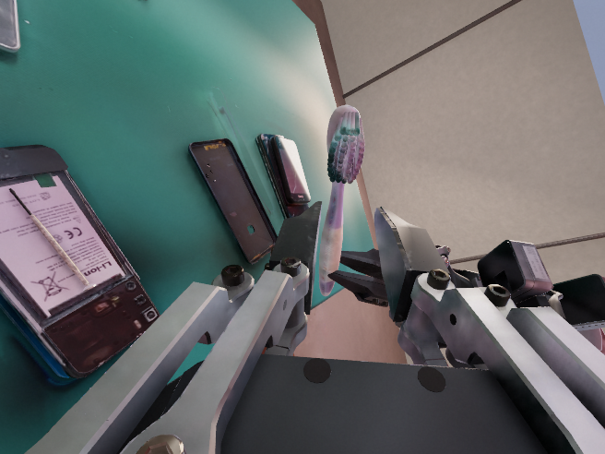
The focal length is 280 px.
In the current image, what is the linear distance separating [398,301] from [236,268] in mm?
48

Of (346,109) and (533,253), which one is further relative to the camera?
(533,253)

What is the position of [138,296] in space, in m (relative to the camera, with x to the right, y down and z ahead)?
(-0.138, 0.061, 0.255)

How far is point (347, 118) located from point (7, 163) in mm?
244

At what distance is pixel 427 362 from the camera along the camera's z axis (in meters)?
0.066

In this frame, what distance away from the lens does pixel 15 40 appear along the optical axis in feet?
0.829

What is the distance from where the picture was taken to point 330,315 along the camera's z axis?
1.943 m

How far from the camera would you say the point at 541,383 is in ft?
0.120

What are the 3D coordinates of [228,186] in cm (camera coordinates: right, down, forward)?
(-9.7, -5.4, 40.2)

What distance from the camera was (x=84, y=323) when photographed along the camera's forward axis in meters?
0.221

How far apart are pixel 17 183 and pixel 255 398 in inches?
10.44

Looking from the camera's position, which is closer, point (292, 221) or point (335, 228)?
point (292, 221)

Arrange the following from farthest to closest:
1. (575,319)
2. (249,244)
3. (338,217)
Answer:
(249,244) → (575,319) → (338,217)

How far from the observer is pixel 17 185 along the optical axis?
0.714ft

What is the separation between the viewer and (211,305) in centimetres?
5.4

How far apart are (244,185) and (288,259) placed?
373 mm

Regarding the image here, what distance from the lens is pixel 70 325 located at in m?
0.215
